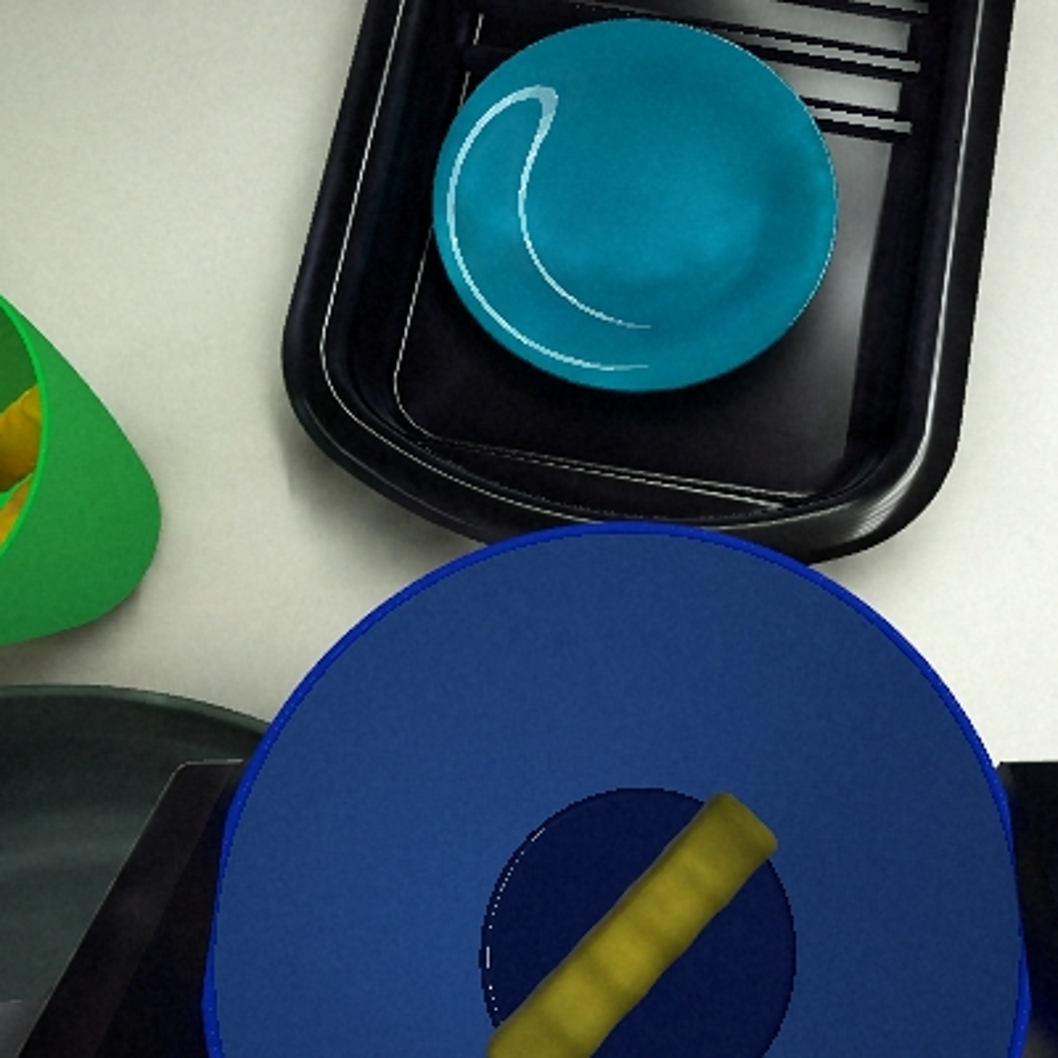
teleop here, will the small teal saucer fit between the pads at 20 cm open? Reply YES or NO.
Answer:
YES
